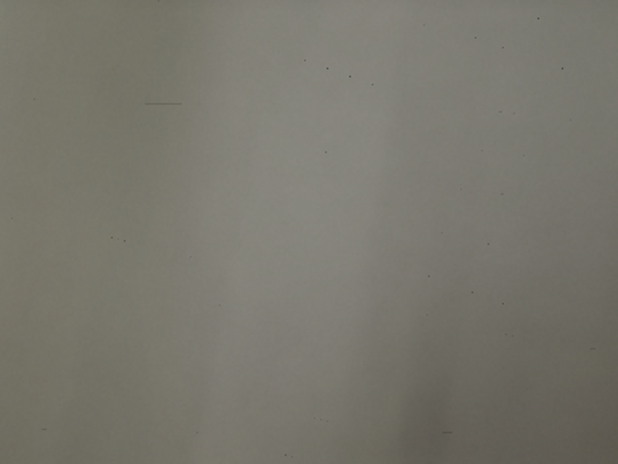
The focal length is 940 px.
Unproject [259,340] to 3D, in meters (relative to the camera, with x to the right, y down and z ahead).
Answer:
(-0.011, 0.025, 0.212)

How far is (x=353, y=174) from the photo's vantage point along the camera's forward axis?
0.217 metres

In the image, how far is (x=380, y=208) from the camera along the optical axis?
0.216m

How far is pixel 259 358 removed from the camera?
0.695 feet

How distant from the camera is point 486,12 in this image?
22.1 cm

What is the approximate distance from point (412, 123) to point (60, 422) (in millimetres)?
106

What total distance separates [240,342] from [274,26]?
0.074m

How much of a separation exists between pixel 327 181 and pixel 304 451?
0.202 ft

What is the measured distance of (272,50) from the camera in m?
0.219

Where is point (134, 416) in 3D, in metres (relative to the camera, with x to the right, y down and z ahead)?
(-0.039, 0.042, 0.210)

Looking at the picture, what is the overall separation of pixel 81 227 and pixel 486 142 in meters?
0.096

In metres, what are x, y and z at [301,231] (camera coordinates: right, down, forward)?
(-0.002, 0.000, 0.215)

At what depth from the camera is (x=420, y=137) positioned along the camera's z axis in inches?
8.57

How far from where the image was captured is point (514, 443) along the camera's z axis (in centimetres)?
21.1

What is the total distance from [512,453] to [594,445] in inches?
0.72

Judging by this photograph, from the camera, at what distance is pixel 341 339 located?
213 mm

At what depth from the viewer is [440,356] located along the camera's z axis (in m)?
0.213

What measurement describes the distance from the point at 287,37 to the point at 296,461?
9.7 cm
